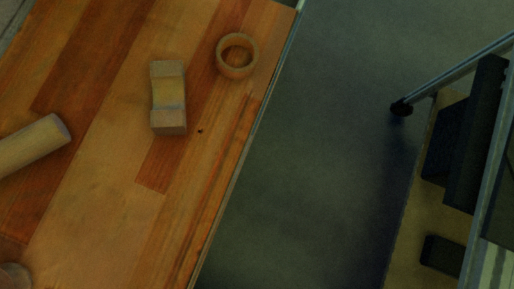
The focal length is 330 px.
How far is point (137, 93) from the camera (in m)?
0.32
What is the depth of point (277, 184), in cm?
84.2
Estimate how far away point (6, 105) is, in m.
0.31
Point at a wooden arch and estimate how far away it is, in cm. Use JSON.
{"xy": [165, 113], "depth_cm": 28.3}
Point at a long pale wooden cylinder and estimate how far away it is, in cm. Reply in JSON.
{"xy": [36, 139], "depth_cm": 27.7}
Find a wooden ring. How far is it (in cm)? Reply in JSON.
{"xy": [247, 40], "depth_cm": 31.6}
